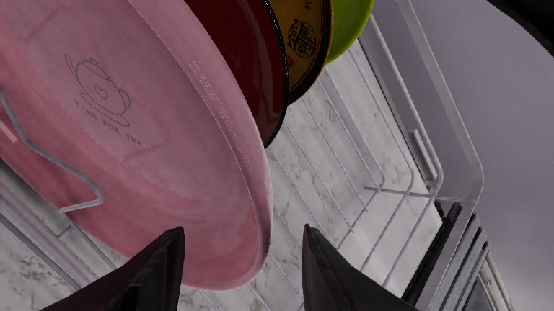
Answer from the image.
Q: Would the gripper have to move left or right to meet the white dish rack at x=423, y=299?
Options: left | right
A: right
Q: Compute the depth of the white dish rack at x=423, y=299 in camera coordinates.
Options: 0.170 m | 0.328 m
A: 0.328 m
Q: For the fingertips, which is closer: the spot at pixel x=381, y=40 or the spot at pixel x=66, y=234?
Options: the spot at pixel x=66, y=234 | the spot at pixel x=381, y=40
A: the spot at pixel x=66, y=234
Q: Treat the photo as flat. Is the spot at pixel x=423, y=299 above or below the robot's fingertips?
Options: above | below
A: below
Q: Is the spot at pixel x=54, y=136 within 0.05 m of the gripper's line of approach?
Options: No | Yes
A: No
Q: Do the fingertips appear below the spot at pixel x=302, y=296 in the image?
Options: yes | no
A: no
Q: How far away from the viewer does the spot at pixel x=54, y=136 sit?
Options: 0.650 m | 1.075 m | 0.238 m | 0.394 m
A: 0.238 m
